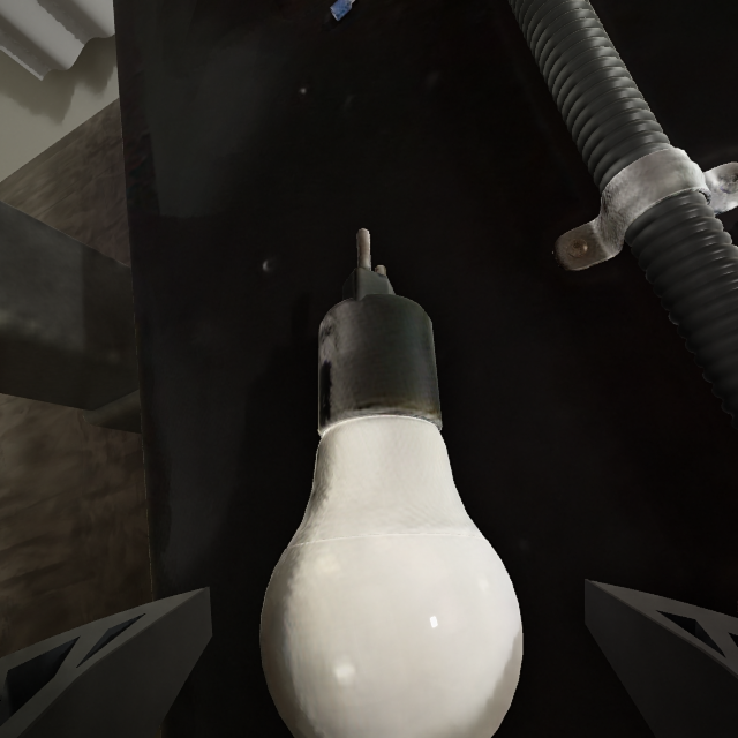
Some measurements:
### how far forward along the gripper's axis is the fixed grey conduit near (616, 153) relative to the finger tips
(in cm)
Approximately 3.1 cm.

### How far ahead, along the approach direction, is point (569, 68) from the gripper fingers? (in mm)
Approximately 45 mm.

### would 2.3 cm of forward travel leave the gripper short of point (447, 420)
Yes.

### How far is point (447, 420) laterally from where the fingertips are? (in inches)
Right by 0.7 in.

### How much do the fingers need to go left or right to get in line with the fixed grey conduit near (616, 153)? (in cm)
Right by 5.8 cm.

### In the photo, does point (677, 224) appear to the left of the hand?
No.

